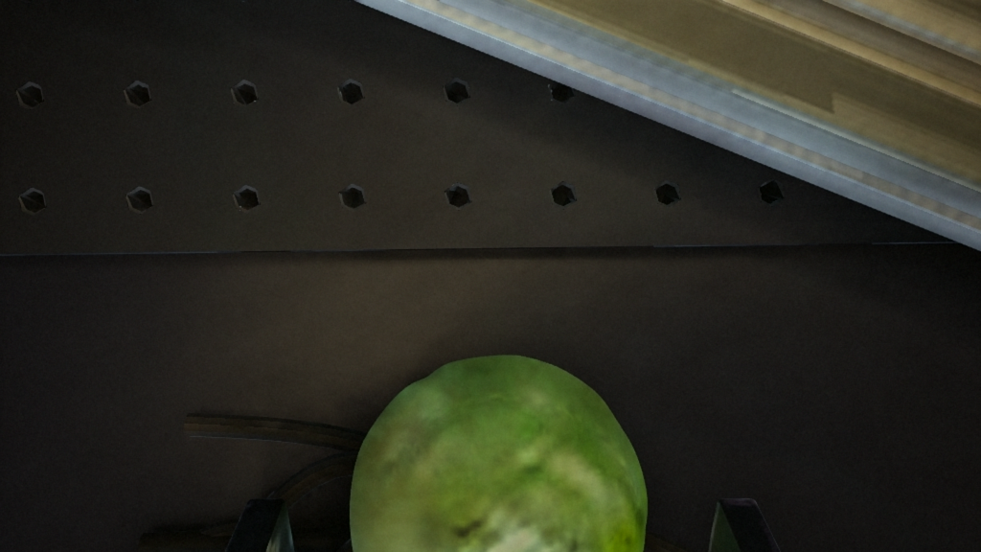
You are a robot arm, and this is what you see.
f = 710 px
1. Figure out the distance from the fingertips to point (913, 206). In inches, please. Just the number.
4.4
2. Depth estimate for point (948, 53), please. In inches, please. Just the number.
5.6
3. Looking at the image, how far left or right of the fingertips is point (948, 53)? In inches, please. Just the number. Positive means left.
-3.5
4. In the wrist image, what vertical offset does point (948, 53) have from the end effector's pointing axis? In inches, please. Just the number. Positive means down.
-3.5
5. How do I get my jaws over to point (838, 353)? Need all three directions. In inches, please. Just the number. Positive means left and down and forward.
(-3.5, -0.4, 1.5)
